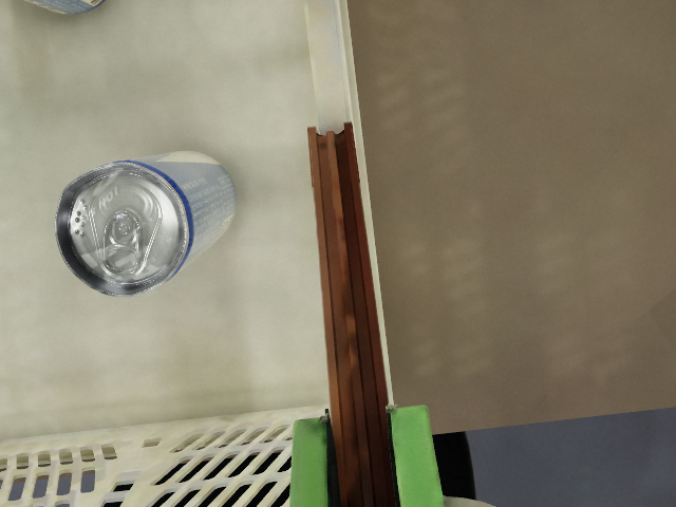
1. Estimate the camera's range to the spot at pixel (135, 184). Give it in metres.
0.307
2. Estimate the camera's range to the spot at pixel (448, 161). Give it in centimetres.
43.9
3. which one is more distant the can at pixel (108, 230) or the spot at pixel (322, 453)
can at pixel (108, 230)
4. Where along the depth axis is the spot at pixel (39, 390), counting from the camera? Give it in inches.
17.9
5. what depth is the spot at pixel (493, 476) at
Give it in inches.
54.9
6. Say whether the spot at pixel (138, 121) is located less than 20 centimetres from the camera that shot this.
no
